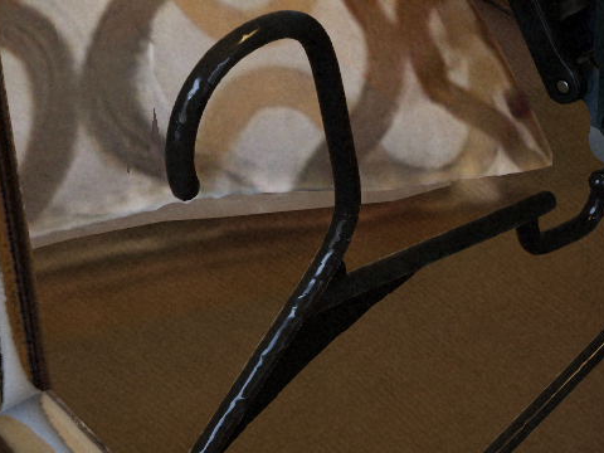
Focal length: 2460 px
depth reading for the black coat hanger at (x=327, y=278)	0.63 meters
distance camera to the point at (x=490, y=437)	1.19 meters
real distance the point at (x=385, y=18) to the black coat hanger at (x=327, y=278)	0.63 meters
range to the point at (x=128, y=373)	1.26 meters
